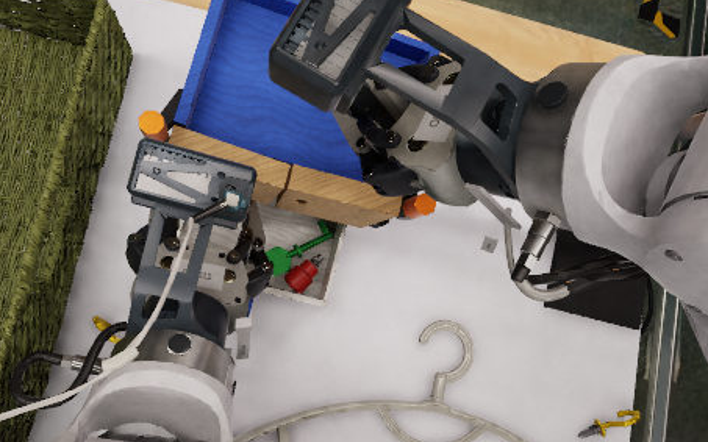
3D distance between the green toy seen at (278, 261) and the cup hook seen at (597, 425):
40.0 cm
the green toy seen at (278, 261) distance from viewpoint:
53.5 cm
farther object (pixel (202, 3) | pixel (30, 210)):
Pixel (202, 3)
